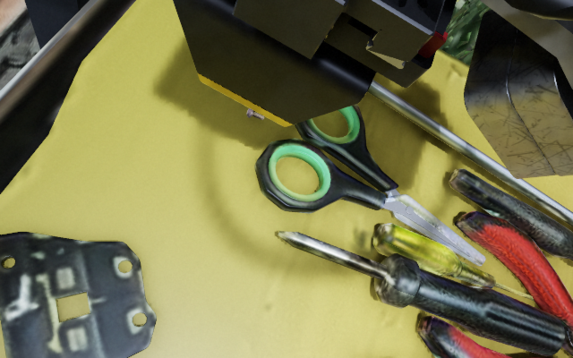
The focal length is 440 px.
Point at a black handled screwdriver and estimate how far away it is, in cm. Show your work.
Position in the image: (412, 286)
Opposite edges: (279, 236), (563, 343)
Span in the image = √((563 − 279)² + (343 − 236)²) = 303 px
Actual span ≈ 13.8 cm
Depth = focal length × actual span ÷ span in the image = 440 × 13.8 ÷ 303 = 20.0 cm
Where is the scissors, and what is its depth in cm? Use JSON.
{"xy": [356, 158], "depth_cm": 21.8}
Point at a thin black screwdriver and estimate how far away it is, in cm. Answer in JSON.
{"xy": [520, 214], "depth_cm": 22.6}
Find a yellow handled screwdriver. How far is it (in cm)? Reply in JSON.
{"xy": [440, 263], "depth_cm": 20.3}
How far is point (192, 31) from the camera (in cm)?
12.6
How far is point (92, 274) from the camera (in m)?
0.167
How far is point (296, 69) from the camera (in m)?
0.123
